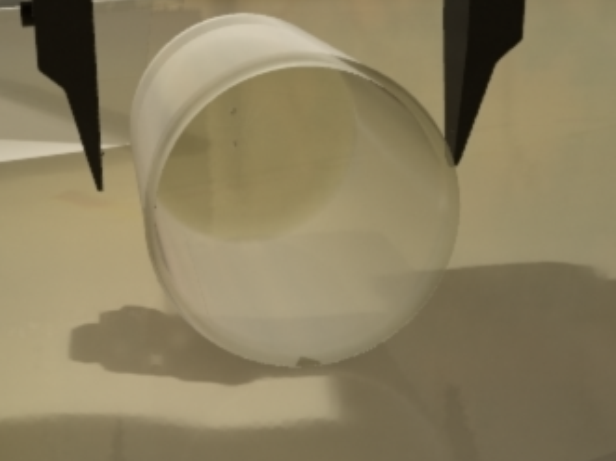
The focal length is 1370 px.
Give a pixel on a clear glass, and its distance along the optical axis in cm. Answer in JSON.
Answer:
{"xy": [335, 166], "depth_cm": 38.1}

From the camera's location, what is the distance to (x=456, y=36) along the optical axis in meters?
0.316

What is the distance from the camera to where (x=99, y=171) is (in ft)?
1.026

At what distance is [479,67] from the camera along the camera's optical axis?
313 mm

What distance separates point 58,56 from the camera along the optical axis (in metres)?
0.293

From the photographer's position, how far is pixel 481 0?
0.999 feet

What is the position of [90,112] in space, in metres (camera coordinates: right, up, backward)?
(-0.048, 0.026, -0.302)

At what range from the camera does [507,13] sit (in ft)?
1.008

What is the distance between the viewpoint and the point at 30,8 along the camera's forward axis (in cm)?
29.5

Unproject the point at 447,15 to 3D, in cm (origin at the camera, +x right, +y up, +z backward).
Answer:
(3.2, 4.9, -32.2)

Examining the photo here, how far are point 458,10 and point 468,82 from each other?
0.053 ft

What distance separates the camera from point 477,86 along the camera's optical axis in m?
0.317

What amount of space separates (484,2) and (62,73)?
9.3 centimetres

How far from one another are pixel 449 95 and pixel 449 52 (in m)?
0.010
